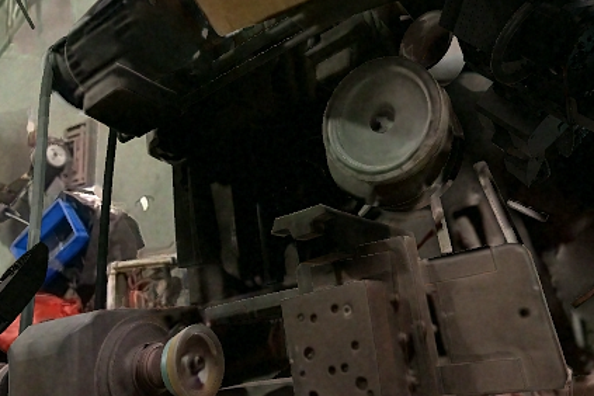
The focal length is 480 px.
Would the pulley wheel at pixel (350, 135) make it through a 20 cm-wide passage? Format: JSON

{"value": true}

